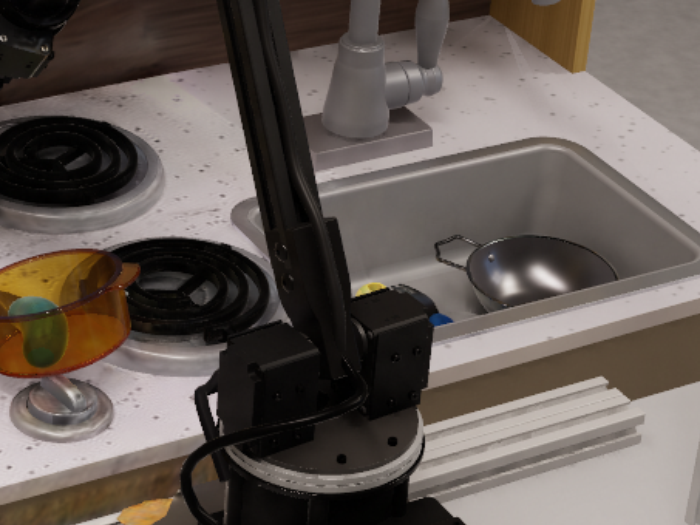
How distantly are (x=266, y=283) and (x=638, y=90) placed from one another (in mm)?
1749

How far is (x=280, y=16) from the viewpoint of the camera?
1021mm

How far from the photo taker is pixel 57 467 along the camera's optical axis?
1185mm

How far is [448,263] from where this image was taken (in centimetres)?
146.3

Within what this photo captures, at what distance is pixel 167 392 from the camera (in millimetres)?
1250

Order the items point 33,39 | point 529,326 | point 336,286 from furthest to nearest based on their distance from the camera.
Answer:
1. point 529,326
2. point 33,39
3. point 336,286

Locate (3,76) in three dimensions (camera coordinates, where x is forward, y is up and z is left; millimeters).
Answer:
(1254, 101, 187)

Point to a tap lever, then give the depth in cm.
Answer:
(431,5), 148.4 cm

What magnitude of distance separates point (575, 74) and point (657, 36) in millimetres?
1553

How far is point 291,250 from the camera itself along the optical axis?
102.2 cm

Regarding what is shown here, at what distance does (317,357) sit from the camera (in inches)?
40.02

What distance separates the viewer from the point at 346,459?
3.377 ft

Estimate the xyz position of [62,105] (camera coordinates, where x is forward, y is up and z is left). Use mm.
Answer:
(1529, 103, 189)

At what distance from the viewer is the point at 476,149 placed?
1.521 metres

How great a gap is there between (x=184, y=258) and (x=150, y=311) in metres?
0.060

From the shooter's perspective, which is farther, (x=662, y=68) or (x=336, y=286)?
(x=662, y=68)

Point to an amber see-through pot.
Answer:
(93, 275)

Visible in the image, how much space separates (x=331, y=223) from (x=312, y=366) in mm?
65

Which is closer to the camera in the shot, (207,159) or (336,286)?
(336,286)
